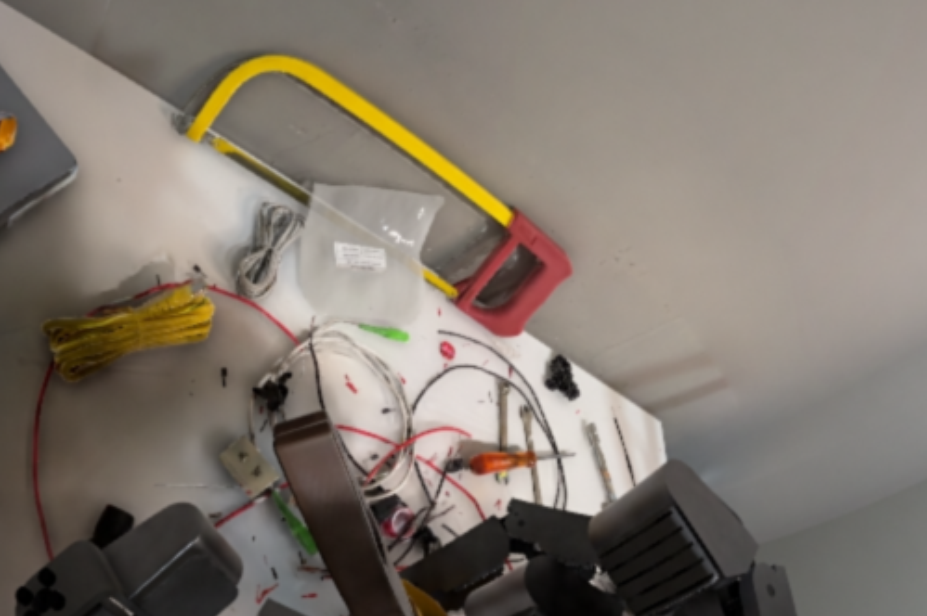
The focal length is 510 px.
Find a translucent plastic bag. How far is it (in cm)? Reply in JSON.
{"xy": [376, 231], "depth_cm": 51.2}
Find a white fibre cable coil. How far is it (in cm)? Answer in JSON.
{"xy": [357, 346], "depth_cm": 46.1}
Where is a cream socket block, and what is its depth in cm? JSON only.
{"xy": [244, 470], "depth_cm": 32.3}
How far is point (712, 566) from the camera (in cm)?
7.1
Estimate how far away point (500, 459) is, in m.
0.483
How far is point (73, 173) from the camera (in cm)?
33.0
